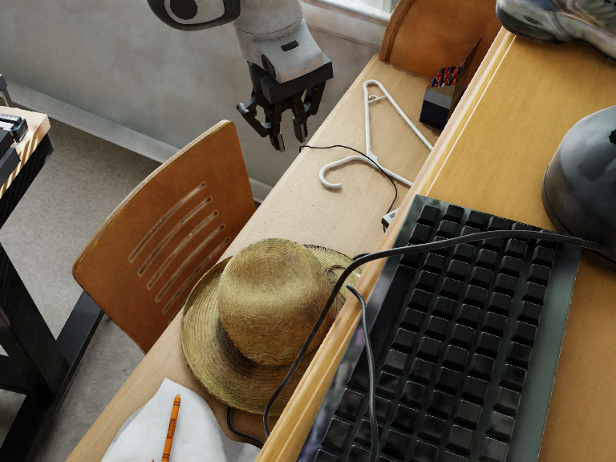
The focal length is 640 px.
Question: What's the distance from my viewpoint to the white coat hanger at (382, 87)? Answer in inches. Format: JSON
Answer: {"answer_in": 51.9}

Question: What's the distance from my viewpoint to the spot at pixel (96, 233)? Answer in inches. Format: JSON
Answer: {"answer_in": 40.2}

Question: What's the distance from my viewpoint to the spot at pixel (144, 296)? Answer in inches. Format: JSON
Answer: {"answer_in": 45.1}

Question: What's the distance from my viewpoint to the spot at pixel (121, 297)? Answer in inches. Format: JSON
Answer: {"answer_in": 42.9}

